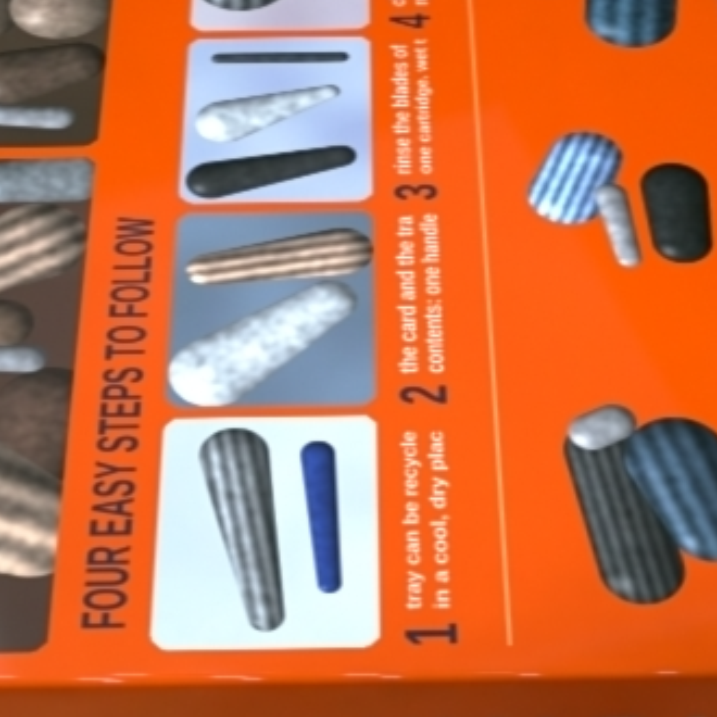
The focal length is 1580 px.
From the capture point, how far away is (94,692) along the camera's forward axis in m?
0.132

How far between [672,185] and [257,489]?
0.054m

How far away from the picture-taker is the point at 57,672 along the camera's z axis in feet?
0.433

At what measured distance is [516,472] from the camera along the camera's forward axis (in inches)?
5.59

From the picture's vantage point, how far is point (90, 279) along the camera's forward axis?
15.5 cm

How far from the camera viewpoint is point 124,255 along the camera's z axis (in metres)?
0.156

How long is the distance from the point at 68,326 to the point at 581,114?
2.27 inches

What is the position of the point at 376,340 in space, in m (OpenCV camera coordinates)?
(0.002, -0.002, 0.150)

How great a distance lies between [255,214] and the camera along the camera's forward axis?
0.522 ft

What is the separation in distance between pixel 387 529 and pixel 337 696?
0.61 inches

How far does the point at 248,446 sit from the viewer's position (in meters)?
0.144

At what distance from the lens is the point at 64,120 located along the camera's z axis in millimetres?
167

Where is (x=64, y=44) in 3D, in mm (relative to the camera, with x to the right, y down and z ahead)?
(-32, -34, 173)

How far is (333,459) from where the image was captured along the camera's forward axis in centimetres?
14.3

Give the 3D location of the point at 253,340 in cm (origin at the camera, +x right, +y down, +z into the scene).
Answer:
(-1.0, -0.2, 15.1)
